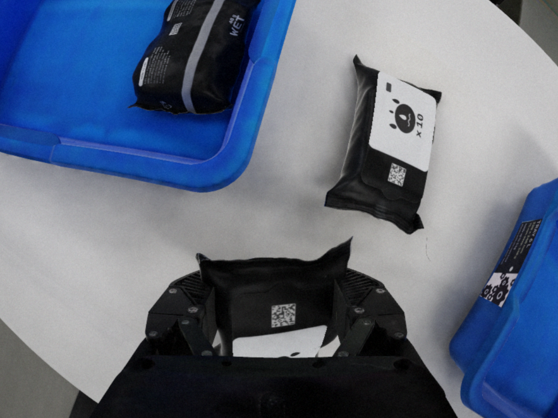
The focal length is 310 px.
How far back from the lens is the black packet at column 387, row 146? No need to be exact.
Approximately 0.20 meters.

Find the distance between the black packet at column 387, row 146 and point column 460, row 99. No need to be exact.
Approximately 0.13 meters.

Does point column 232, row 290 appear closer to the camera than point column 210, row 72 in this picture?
Yes.

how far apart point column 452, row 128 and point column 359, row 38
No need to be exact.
Approximately 0.12 meters.

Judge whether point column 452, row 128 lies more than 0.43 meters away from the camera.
No.

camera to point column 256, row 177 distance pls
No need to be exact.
Approximately 0.23 meters.

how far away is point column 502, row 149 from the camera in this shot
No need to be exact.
Approximately 0.25 meters.

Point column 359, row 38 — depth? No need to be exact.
Approximately 0.24 meters.

